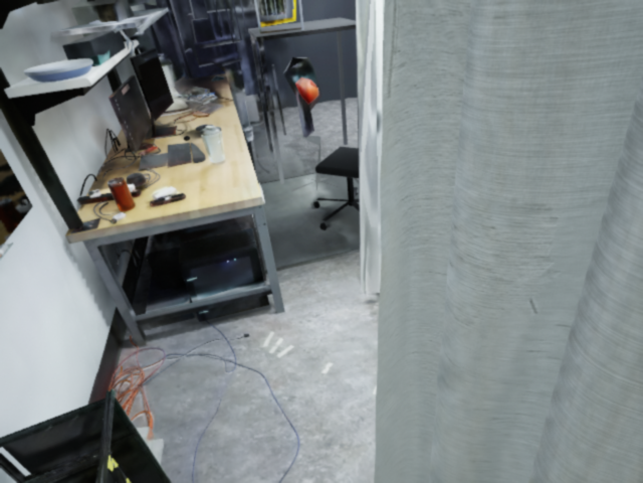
The scene depth at the reddish-orange cylinder at (128,203) is one hundred ninety-eight centimetres.
The range from the camera to the point at (18,124) is one hundred sixty-one centimetres.
Seen from the camera, the point at (211,299) lies at a depth of two hundred twenty-nine centimetres.
Ranking the point at (259,439) and the point at (19,290) by depth, the farther comes out as the point at (259,439).
